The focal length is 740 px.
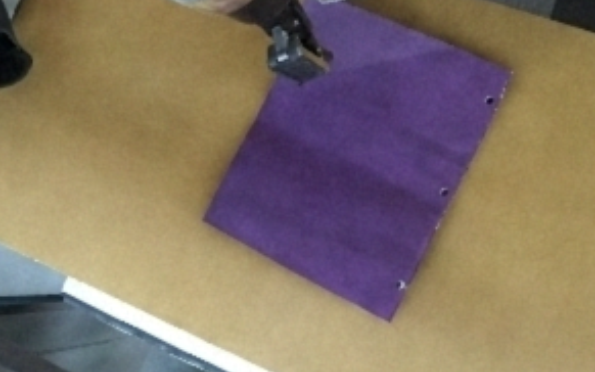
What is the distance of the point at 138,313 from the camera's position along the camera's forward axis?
5.277 feet

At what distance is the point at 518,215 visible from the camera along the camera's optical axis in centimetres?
75.4

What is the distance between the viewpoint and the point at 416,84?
78.5 cm

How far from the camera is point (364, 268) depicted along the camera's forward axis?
776mm

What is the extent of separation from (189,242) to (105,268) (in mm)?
107

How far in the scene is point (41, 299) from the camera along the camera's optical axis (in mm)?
1599

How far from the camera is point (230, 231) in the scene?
819 millimetres

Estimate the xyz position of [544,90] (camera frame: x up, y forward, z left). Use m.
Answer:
(0.100, 0.762, -0.259)

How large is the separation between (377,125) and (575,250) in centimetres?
24.0

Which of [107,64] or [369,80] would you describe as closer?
[369,80]

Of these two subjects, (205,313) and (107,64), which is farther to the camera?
(107,64)

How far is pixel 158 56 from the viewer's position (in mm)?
876

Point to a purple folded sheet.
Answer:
(319,203)

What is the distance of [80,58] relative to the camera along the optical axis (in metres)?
0.901

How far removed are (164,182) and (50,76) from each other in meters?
0.206

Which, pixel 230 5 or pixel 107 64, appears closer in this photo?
pixel 230 5

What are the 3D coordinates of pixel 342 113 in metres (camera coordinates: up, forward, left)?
(0.080, 0.803, -0.049)

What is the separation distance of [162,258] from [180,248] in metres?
0.025
